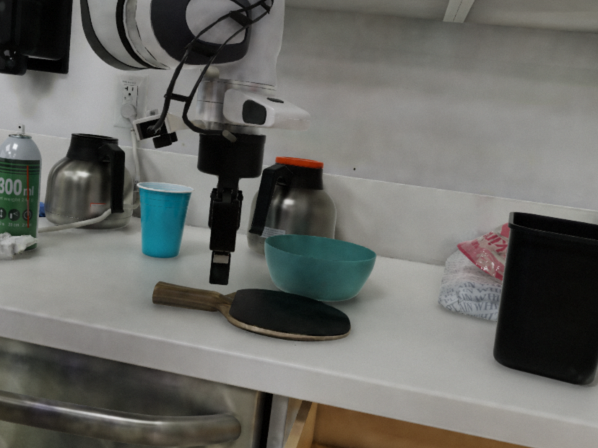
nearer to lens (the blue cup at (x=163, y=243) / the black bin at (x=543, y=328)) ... The black bin.
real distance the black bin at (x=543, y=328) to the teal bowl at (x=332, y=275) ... 27.8 centimetres.
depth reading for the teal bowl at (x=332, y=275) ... 82.2 centimetres.
